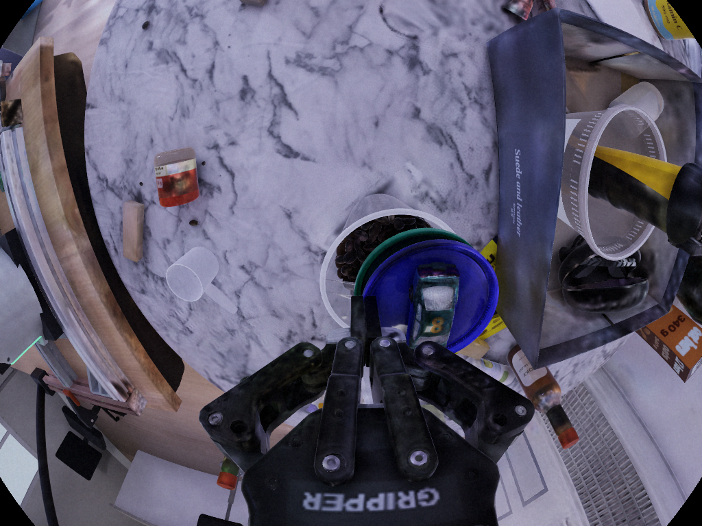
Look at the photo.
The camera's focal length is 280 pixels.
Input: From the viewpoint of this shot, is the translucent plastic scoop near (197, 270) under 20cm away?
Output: No.
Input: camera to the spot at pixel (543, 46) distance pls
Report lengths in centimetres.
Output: 12.4cm.
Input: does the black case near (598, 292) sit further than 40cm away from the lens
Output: No.
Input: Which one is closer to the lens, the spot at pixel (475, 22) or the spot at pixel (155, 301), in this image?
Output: The spot at pixel (475, 22).
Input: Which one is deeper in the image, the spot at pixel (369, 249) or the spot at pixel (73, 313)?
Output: The spot at pixel (73, 313).
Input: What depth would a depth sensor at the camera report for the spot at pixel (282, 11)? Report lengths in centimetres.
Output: 18.9cm.
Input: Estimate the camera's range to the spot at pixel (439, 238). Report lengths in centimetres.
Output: 16.1cm.
